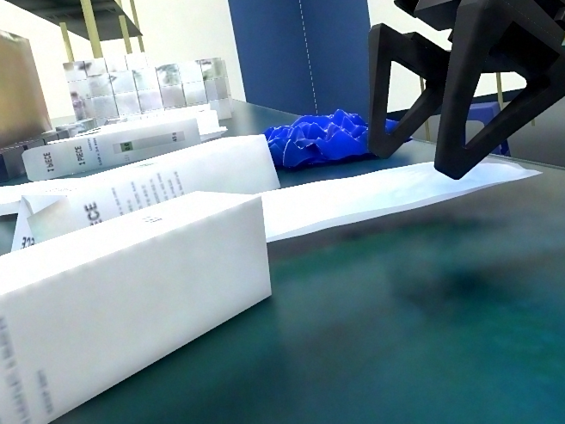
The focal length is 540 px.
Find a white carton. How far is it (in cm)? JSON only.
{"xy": [181, 132], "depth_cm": 72.2}
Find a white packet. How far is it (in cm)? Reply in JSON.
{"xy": [301, 204], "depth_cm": 26.2}
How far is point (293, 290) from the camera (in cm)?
21.4
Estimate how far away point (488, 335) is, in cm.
16.0
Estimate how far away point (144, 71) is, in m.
1.142
